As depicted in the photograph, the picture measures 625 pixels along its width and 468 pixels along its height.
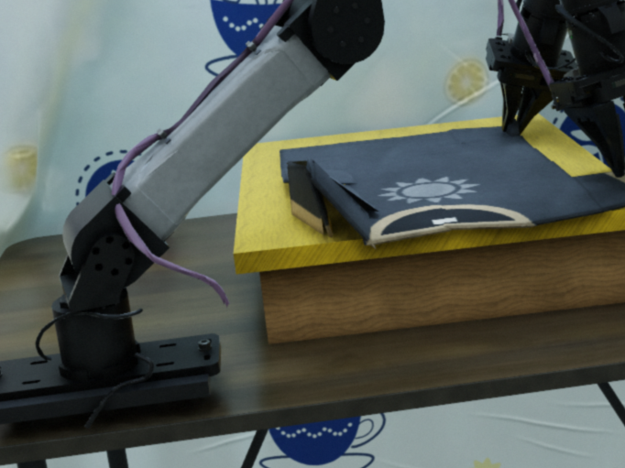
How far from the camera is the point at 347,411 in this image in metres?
0.886

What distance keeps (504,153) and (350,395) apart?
41.9cm

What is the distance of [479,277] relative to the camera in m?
1.001

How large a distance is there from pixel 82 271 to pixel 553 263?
43.2 centimetres

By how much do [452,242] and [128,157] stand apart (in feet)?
0.979

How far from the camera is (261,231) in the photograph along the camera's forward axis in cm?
102.1

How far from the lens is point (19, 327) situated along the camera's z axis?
3.703ft

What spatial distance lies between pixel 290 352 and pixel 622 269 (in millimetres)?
322

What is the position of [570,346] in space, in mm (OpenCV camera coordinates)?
(226, 99, 934)

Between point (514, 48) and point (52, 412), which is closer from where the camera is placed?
point (52, 412)

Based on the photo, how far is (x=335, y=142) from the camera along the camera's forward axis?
1359mm

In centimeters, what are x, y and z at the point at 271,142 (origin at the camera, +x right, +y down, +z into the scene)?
(-5.3, -11.9, 139.8)

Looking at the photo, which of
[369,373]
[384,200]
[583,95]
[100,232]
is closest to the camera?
[100,232]

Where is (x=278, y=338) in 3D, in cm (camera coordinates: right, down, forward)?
(-3.2, 9.8, 101.1)

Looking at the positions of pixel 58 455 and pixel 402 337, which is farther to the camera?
pixel 402 337

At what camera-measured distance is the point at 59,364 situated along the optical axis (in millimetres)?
927

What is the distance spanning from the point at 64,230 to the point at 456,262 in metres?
0.354

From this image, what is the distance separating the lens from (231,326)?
41.99 inches

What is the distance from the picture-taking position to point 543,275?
1.003m

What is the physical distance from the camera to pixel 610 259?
3.284 feet

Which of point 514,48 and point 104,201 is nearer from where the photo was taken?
point 104,201

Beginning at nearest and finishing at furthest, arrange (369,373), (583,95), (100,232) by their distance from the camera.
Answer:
1. (100,232)
2. (369,373)
3. (583,95)

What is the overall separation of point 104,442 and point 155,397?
0.054m
